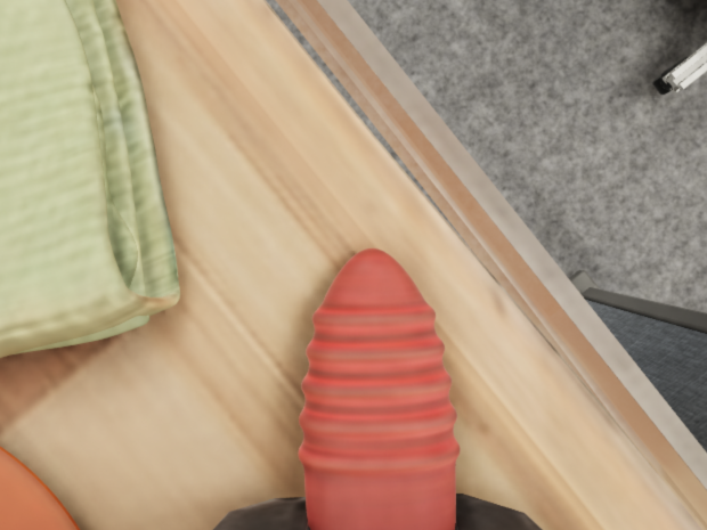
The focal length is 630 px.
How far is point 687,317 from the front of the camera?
45.9 cm

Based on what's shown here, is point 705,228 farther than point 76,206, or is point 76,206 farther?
point 705,228

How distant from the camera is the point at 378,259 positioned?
0.303 feet

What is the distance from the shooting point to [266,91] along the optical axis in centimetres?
9.7

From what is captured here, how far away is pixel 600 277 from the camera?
2.277 ft

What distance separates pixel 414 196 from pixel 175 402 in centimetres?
5.0

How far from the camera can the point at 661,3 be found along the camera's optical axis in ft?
2.23

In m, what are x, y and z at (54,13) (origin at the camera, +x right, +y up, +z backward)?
(-0.039, 0.033, -0.084)

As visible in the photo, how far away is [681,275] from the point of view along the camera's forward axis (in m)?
0.69

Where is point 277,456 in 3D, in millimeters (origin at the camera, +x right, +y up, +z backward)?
(-12, -30, -100)

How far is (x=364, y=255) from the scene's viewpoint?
93mm

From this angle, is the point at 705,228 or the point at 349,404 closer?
the point at 349,404

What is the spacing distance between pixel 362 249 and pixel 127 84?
42 mm

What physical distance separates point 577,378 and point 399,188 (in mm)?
41

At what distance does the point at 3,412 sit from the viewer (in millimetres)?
100

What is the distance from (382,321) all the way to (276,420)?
26 mm

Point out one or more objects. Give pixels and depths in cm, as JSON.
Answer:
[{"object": "red-handled utensil", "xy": [365, 416], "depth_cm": 8.4}]

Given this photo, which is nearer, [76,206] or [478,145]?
[76,206]
